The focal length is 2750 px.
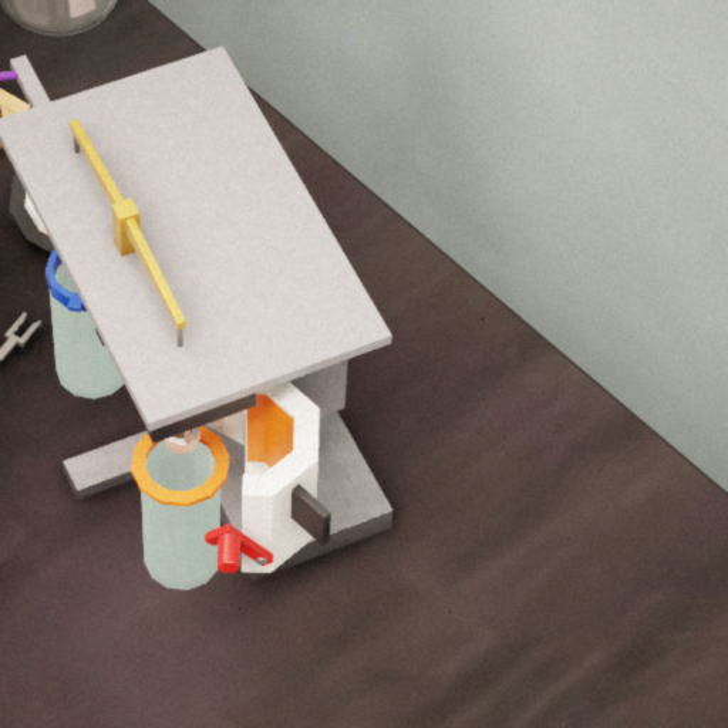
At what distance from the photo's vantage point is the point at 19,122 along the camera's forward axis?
62.99 inches

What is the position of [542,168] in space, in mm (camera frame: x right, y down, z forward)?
(140, -153, 2153)

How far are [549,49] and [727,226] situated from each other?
19.0cm

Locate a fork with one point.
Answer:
[16, 340]

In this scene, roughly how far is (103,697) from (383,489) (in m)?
0.225

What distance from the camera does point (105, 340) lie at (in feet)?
4.967

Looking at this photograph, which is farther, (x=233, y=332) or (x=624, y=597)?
(x=624, y=597)

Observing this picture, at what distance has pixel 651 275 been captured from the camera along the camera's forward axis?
2.121m

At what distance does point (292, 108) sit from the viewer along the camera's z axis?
7.905 ft

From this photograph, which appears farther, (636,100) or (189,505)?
(636,100)

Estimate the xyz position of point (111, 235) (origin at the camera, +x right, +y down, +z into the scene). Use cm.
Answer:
(-14.3, -7.3, 155.6)

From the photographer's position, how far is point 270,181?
1583 mm

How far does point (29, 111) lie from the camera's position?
5.266ft

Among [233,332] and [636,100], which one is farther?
[636,100]

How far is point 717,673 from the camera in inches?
65.55

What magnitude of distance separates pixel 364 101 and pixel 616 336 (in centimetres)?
29.7

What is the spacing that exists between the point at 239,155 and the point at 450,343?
26.4 cm

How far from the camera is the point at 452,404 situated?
1770mm

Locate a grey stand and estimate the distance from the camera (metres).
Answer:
(223, 239), 1.557 metres
